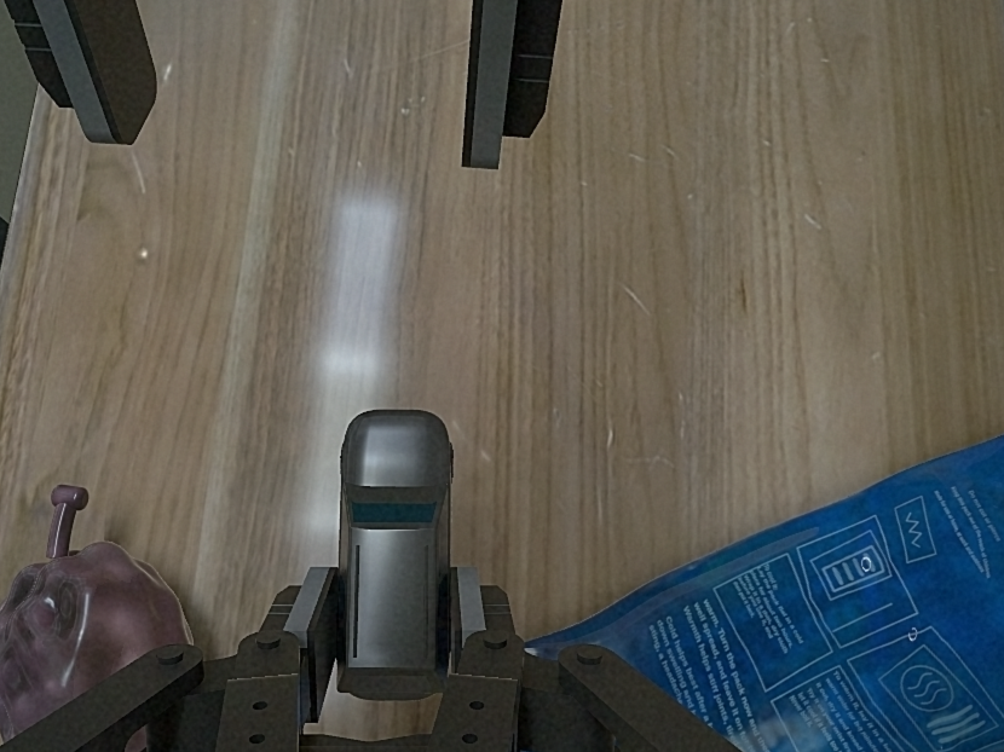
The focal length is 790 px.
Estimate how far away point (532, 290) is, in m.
0.353
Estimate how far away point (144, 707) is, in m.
0.140
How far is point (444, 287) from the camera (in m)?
0.354
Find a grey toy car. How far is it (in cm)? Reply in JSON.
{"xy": [416, 525], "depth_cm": 19.4}
